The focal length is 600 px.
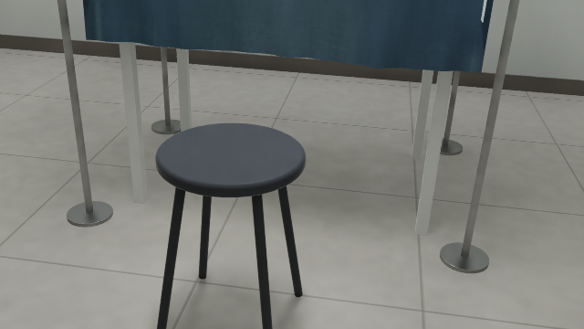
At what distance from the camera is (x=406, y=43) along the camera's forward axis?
1548 mm

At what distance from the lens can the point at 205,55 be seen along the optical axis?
3.32m

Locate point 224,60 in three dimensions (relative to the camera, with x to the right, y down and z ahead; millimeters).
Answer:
(-372, -574, 3318)

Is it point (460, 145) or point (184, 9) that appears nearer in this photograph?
point (184, 9)

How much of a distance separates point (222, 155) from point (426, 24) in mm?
649

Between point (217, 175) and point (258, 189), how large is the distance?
0.289 feet

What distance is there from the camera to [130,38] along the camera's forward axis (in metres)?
1.66

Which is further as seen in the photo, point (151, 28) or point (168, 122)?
point (168, 122)

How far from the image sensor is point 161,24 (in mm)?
1620

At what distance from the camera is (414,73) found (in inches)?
125.30

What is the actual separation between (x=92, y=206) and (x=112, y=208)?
63 millimetres

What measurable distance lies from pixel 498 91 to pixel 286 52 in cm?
55.4

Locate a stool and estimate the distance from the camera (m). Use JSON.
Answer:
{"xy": [280, 156], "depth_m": 1.258}

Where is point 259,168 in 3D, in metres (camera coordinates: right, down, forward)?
(-0.065, 0.008, 1.205)

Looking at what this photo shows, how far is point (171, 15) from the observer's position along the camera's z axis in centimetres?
160.9

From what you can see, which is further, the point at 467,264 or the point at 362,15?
the point at 467,264

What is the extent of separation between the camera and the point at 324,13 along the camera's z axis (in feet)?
5.07

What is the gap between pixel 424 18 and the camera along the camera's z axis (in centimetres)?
151.4
